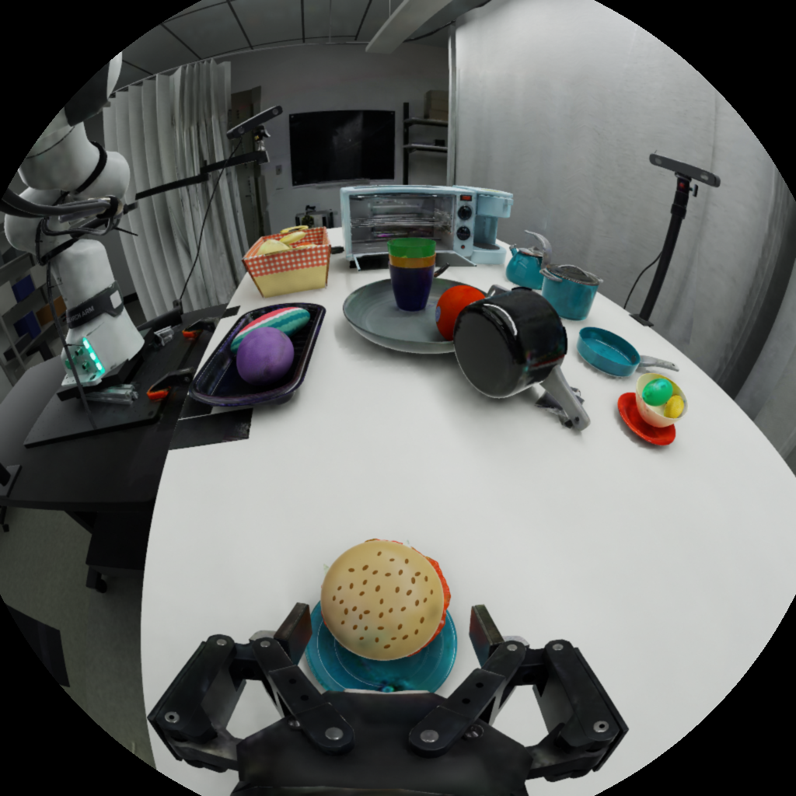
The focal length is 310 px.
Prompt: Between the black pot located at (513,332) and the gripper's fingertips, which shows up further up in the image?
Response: The black pot located at (513,332) is further up in the image.

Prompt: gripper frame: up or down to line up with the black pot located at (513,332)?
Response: The gripper should go up.

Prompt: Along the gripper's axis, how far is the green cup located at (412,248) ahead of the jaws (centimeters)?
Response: Still 22.8 cm.

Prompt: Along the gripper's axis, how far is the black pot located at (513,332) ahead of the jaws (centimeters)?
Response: Still 10.2 cm.

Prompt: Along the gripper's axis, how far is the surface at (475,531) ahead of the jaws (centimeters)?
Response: Still 7.8 cm.

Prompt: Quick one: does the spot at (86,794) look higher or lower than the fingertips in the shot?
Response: The spot at (86,794) is lower in the shot.

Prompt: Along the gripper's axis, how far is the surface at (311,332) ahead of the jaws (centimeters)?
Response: Still 23.3 cm.

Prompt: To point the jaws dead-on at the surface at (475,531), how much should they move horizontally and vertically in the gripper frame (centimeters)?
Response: You'd move 6.6 cm right and 2.4 cm up.

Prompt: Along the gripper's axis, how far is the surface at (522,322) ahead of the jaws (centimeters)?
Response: Still 10.4 cm.

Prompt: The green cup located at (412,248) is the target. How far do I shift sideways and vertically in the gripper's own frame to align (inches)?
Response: You'd move 1.0 in right and 14.6 in up.

